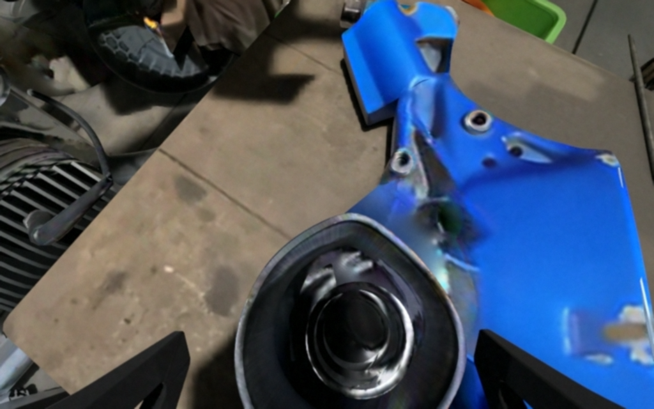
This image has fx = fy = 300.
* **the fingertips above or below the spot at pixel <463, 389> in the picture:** above
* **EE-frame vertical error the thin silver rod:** up: 1.7 inches
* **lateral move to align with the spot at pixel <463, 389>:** right: 2.5 inches
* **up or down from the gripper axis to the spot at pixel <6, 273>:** down
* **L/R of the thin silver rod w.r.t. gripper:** right
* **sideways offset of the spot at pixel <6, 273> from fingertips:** left: 10.0 inches
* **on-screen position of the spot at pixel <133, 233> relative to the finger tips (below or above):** above
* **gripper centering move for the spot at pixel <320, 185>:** left: 0.3 inches and up: 0.5 inches
